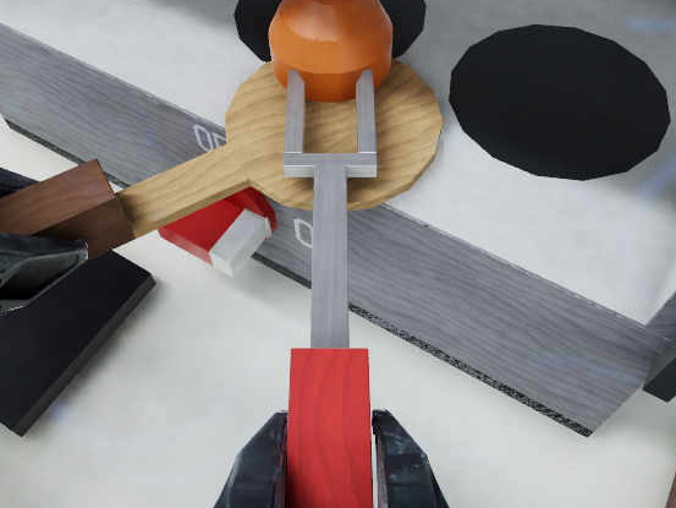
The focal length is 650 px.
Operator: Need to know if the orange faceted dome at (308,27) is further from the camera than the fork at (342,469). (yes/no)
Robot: yes
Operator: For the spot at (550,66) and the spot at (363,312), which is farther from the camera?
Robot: The spot at (363,312).
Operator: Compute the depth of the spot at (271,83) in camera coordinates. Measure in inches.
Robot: Maybe 8.4 inches.
